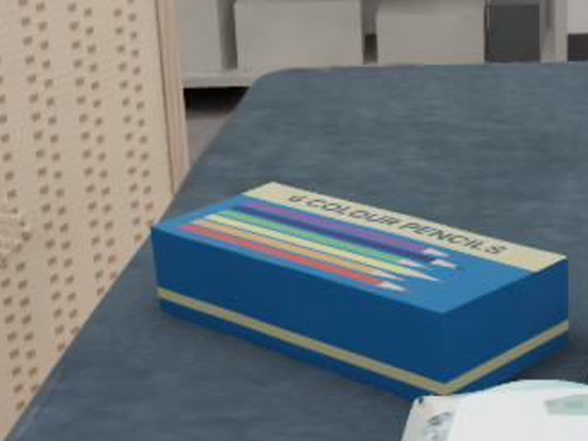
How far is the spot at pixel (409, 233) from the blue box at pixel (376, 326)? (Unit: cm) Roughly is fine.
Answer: roughly 9cm
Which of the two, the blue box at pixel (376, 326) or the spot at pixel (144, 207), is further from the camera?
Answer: the spot at pixel (144, 207)
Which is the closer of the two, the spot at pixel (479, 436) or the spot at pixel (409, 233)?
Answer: the spot at pixel (479, 436)
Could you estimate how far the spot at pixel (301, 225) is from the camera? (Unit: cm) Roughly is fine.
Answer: roughly 87cm
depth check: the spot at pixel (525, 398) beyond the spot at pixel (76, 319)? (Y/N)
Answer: N
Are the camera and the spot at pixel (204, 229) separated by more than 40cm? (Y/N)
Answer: Y
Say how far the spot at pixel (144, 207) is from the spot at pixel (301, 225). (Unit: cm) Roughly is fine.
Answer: roughly 97cm
